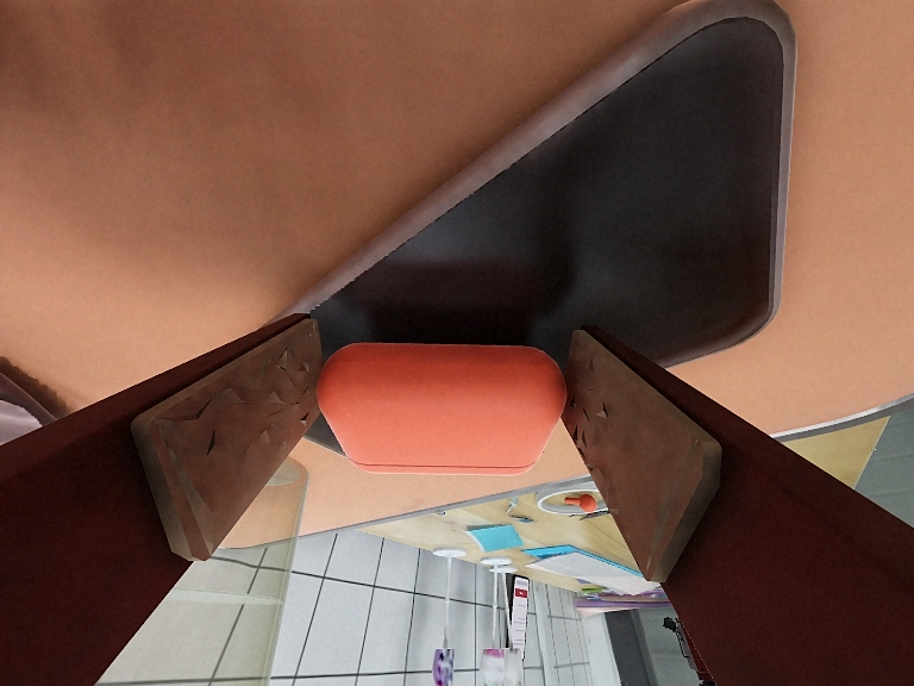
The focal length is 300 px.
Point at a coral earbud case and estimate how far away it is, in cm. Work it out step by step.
Location: (379, 431)
Opposite edges: (318, 407), (562, 411)
Size in pixels = √((562 − 318)² + (411 − 407)²) = 244 px
Physical size ≈ 5.0 cm
Depth = focal length × physical size / size in pixels = 300 × 5.0 / 244 = 6.1 cm
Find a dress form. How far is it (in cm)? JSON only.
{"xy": [438, 671], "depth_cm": 43.8}
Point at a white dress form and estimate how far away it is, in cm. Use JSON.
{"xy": [514, 661], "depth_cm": 57.0}
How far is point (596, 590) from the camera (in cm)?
91.2
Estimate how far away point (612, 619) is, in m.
1.009
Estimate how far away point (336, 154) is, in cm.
6.1
